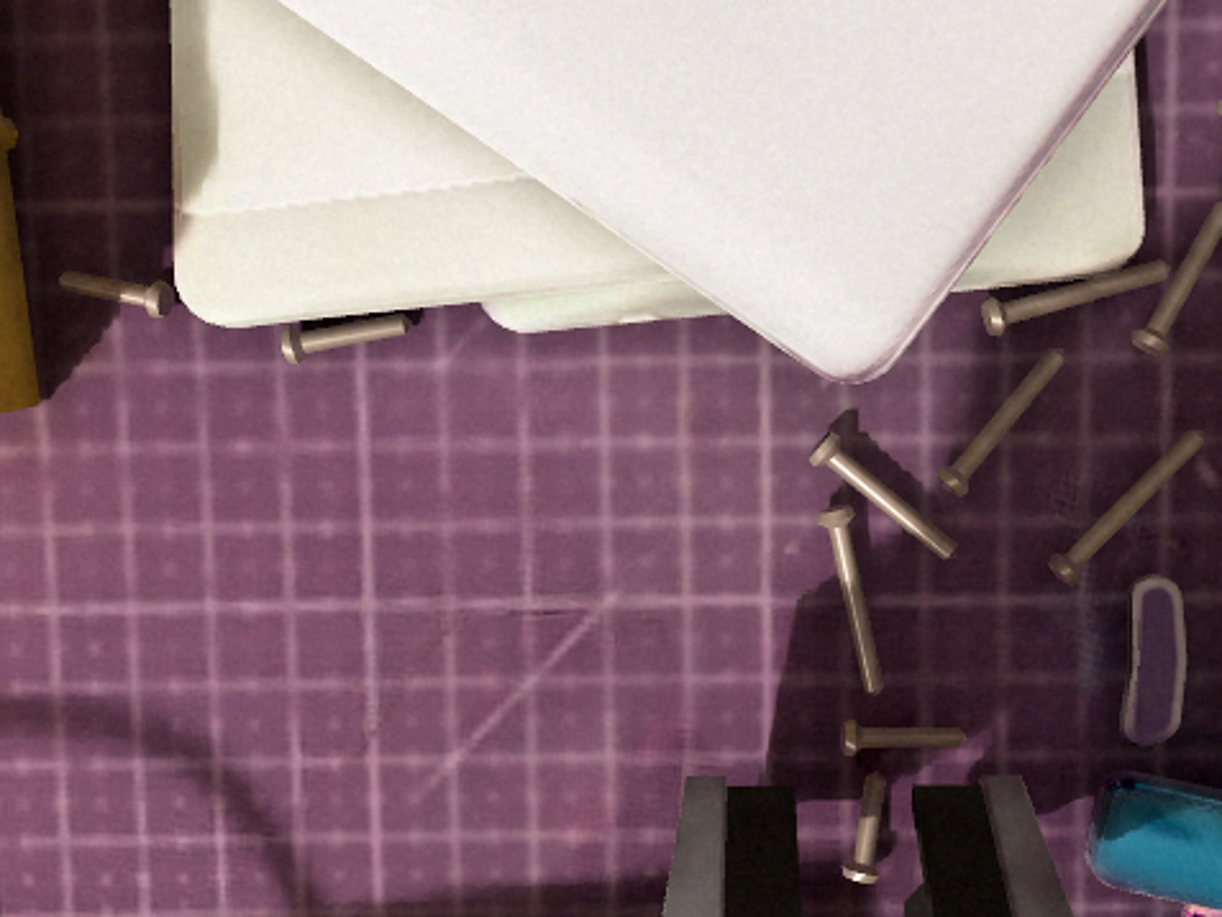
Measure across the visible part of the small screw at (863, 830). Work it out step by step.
Physical span: about 1.3 cm
Edge pixels: (861, 883), (867, 776)
Apparent span = sqrt((867 - 861)^2 + (883 - 776)^2) = 107 px
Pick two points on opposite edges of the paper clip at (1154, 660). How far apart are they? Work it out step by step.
Physical span: about 2.1 cm
Edge pixels: (1149, 745), (1160, 573)
Apparent span = sqrt((1160 - 1149)^2 + (745 - 573)^2) = 172 px
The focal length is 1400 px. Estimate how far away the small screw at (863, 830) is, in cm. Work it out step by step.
Depth = focal length * physical span / apparent span = 1400 * 1.3 / 107 = 17.0 cm
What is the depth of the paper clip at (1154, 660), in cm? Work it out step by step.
Depth = focal length * physical span / apparent span = 1400 * 2.1 / 172 = 17.1 cm
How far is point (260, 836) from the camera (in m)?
0.176
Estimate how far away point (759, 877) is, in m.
0.140
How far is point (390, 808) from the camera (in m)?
0.175
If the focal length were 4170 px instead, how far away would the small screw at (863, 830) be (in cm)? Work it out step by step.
Depth = focal length * physical span / apparent span = 4170 * 1.3 / 107 = 50.7 cm
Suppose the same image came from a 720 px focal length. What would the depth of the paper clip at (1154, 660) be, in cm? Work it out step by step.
Depth = focal length * physical span / apparent span = 720 * 2.1 / 172 = 8.8 cm
